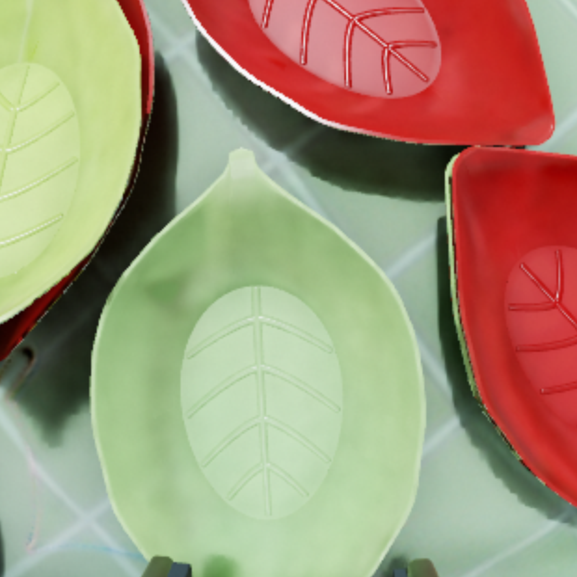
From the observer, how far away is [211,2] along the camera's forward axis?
13.4cm

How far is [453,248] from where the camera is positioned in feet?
0.403

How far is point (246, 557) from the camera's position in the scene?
0.139m

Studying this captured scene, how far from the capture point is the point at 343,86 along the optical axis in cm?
14.6

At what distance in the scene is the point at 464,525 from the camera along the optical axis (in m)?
0.147

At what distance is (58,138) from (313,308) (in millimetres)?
75

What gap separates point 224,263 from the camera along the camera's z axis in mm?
138

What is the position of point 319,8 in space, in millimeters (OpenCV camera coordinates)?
(8, -75, 146)

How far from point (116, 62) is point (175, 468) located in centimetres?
9.8

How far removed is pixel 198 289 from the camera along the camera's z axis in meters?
0.140

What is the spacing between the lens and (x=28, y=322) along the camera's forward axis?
0.414ft

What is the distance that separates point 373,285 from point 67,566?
0.379 ft

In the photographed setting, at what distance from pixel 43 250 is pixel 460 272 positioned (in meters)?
0.092

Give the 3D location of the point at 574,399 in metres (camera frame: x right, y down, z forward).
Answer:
(0.073, 0.029, 0.139)

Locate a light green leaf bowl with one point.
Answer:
(218, 311)
